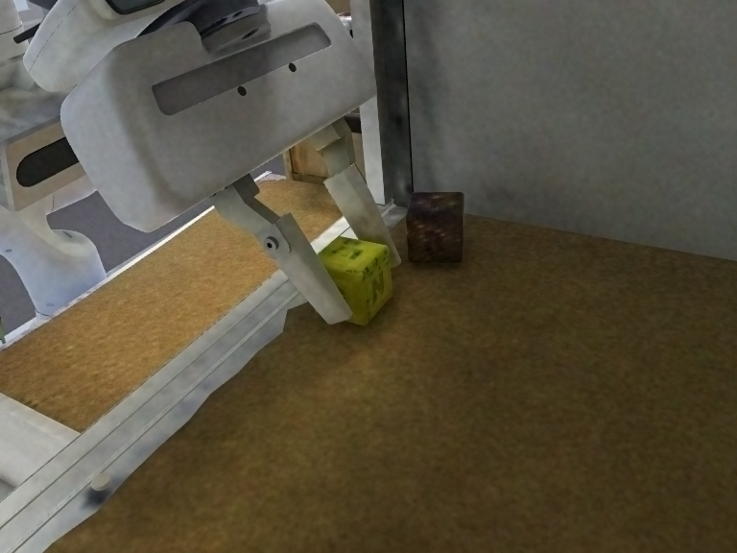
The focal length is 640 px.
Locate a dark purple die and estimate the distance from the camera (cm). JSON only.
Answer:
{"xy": [439, 243], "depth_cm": 41.7}

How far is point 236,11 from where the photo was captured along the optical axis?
32.0 centimetres

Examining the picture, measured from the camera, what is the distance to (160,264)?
0.947 metres

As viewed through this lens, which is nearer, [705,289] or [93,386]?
[705,289]

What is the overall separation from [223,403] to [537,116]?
26.5 centimetres

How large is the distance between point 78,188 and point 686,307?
80.3cm

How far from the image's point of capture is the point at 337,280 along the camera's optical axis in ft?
1.199

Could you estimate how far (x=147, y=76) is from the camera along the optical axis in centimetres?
28.5

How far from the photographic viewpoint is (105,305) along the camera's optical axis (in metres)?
0.862

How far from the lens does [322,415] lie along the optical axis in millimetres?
318

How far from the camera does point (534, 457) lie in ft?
0.935

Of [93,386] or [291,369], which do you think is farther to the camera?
[93,386]

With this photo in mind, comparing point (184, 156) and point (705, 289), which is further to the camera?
point (705, 289)

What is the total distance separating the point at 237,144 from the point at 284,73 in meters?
0.064

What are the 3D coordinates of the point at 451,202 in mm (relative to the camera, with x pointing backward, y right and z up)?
(-420, 54, 49)

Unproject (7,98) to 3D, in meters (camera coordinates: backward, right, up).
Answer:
(-0.352, -0.198, 0.097)

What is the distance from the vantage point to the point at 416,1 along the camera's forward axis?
0.420m

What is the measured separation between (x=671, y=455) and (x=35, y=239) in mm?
828
